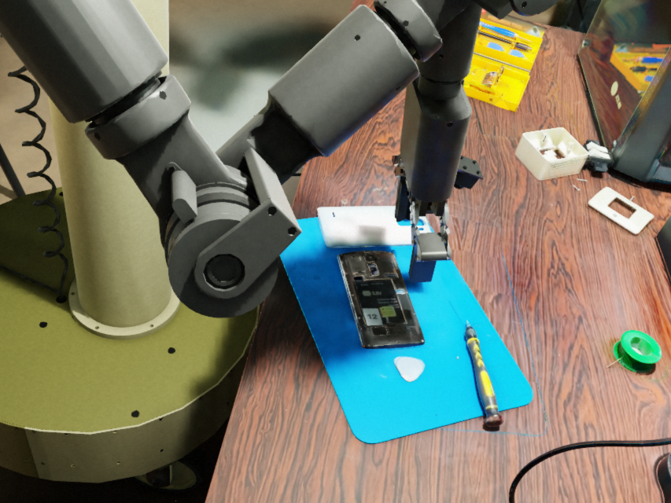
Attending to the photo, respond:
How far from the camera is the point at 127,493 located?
1.338m

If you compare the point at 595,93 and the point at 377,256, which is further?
the point at 595,93

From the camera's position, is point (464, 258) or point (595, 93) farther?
point (595, 93)

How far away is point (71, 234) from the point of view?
106.1 cm

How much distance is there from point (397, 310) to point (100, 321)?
0.619m

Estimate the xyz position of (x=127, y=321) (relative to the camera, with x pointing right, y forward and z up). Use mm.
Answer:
(-349, 1166, -117)

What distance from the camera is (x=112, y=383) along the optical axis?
111.2 cm

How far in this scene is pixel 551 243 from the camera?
2.961ft

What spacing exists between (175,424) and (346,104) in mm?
790

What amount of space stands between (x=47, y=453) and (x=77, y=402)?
9.4 centimetres

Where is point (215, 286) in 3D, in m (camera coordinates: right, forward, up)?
(-0.072, 0.418, -0.021)

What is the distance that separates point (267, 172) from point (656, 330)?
0.567 meters

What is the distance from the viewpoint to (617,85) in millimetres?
1077

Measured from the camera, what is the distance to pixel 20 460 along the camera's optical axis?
1113 millimetres

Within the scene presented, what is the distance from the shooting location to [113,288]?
1.105m

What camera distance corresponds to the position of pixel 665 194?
1.022 meters

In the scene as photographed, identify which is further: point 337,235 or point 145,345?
point 145,345
